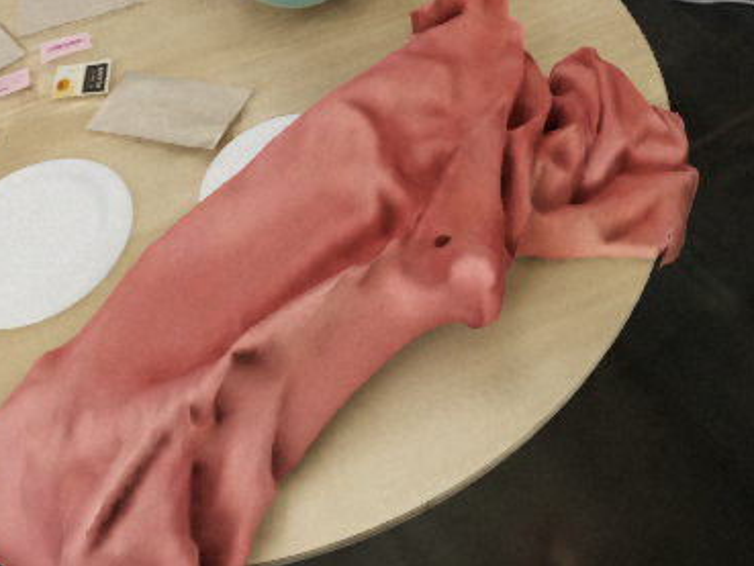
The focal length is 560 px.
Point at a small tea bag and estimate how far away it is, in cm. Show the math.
Location: (82, 78)
Edges: (53, 82), (109, 75)
Size in pixels = sqrt((109 - 53)**2 + (82 - 75)**2) = 56 px
Actual size ~ 6.7 cm
Depth = focal length * actual size / size in pixels = 560 * 6.7 / 56 = 67.0 cm
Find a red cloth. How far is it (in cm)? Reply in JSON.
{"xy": [372, 236], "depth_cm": 44.4}
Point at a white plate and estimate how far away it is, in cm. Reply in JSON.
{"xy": [45, 221], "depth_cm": 54.0}
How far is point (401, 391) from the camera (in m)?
0.433
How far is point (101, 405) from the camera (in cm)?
38.8
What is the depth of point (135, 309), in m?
0.449
